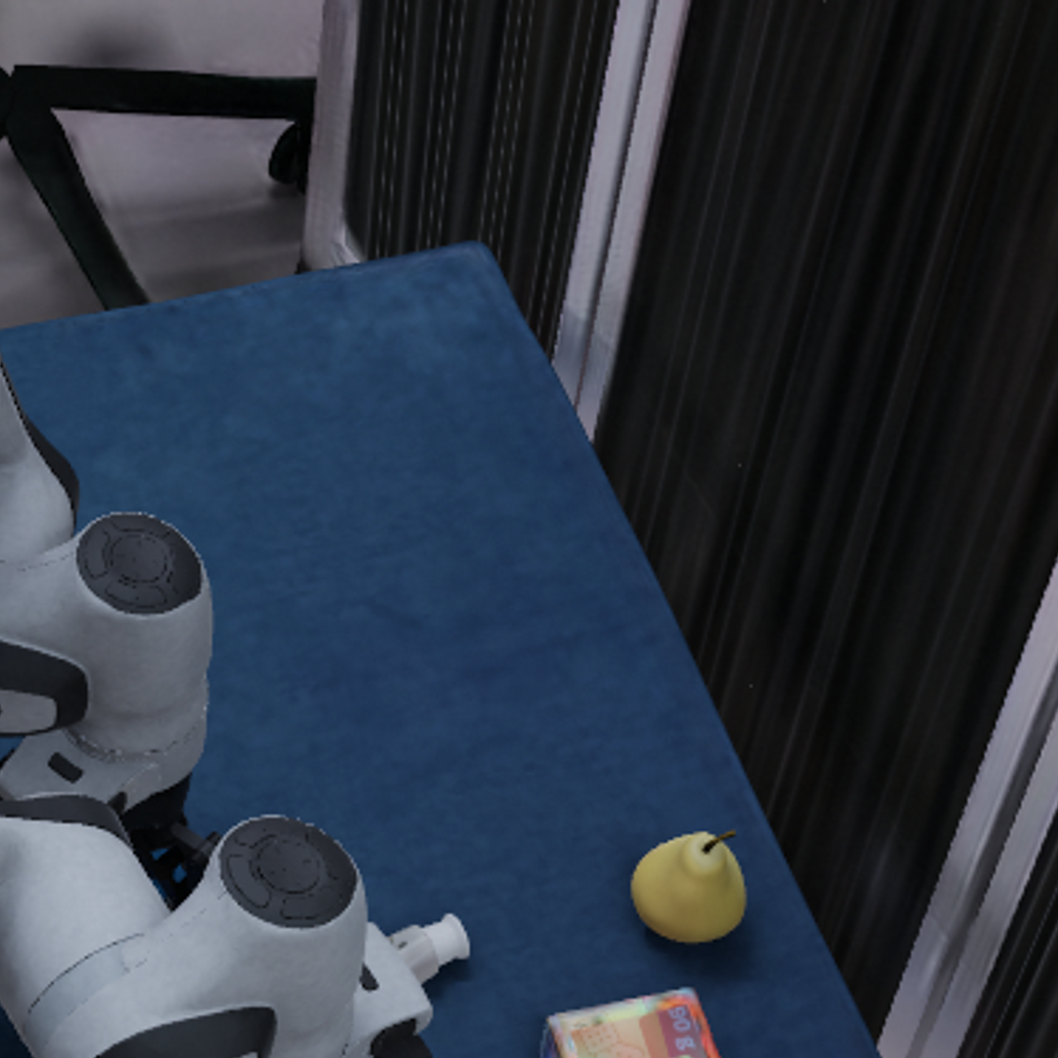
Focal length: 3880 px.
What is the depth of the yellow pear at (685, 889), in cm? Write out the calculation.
True span ≈ 7.1 cm
Edges: (633, 899), (743, 879)
Span in pixels = √((743 - 633)² + (899 - 879)²) = 112 px
Distance = focal length × true span / span in pixels = 3880 × 7.1 / 112 = 246.0 cm
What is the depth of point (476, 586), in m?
2.629
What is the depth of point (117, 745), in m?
2.221
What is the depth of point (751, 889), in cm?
250.9
